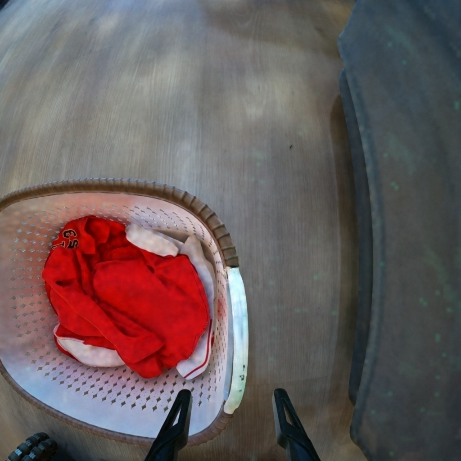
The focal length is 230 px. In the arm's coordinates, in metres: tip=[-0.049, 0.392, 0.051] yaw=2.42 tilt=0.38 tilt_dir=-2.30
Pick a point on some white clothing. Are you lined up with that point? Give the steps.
White clothing: at (138, 233)
Going straight down, the gripper lands at: (232, 340)
Error right in the image ≈ -0.103 m
Error up in the image ≈ 0.085 m
Image right, in the arm's axes = (cos(yaw), sin(yaw)) = (cos(2.42), sin(2.42)) = (-0.751, 0.661)
Image up, in the arm's axes = (-sin(yaw), cos(yaw)) = (-0.661, -0.751)
Move = error right * image right + error up * image up = -0.103 * (-0.751, 0.661) + 0.085 * (-0.661, -0.751) = (0.021, -0.132) m
Goal = tip + move = (-0.049, 0.392) + (0.021, -0.132) = (-0.028, 0.260) m
Length of the move = sqrt(0.021^2 + (-0.132)^2) = 0.134 m
Lined up (within 0.02 m)? 0.134 >= 0.02, so no
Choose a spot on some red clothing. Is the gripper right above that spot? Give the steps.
Red clothing: at (151, 292)
Going straight down, the gripper lands at: (232, 340)
Error right in the image ≈ -0.088 m
Error up in the image ≈ 0.021 m
Image right, in the arm's axes = (cos(yaw), sin(yaw)) = (cos(2.42), sin(2.42)) = (-0.751, 0.661)
Image up, in the arm's axes = (-sin(yaw), cos(yaw)) = (-0.661, -0.751)
Move = error right * image right + error up * image up = -0.088 * (-0.751, 0.661) + 0.021 * (-0.661, -0.751) = (0.052, -0.074) m
Goal = tip + move = (-0.049, 0.392) + (0.052, -0.074) = (0.003, 0.318) m
Length of the move = sqrt(0.052^2 + (-0.074)^2) = 0.090 m
Lined up (within 0.02 m)? 0.090 >= 0.02, so no
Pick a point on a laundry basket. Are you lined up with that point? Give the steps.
Laundry basket: at (101, 201)
Going straight down, the gripper lands at: (232, 340)
Error right in the image ≈ -0.117 m
Error up in the image ≈ 0.110 m
Image right, in the arm's axes = (cos(yaw), sin(yaw)) = (cos(2.42), sin(2.42)) = (-0.751, 0.661)
Image up, in the arm's axes = (-sin(yaw), cos(yaw)) = (-0.661, -0.751)
Move = error right * image right + error up * image up = -0.117 * (-0.751, 0.661) + 0.110 * (-0.661, -0.751) = (0.015, -0.160) m
Goal = tip + move = (-0.049, 0.392) + (0.015, -0.160) = (-0.034, 0.232) m
Length of the move = sqrt(0.015^2 + (-0.160)^2) = 0.161 m
Lined up (within 0.02 m)? 0.161 >= 0.02, so no
